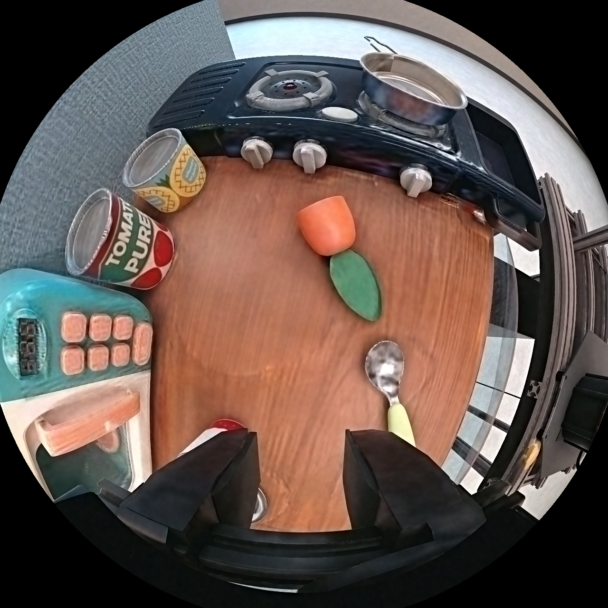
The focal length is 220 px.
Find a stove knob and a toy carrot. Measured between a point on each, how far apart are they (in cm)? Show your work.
Stove knob: at (311, 158), depth ≈ 14.9 cm
Toy carrot: at (330, 229), depth ≈ 13.3 cm
Gap across the image ≈ 7.0 cm
Depth gap = 14.9 - 13.3 = 1.6 cm
Straight-line distance = √(gap across the image² + depth gap²) = √(7.0² + 1.6²) = 7.2 cm
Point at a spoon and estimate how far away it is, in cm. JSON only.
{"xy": [382, 359], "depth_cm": 15.5}
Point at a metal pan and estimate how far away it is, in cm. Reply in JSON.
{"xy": [413, 97], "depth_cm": 9.4}
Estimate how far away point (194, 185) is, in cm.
16.6
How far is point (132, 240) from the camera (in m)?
0.118
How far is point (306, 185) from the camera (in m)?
0.173
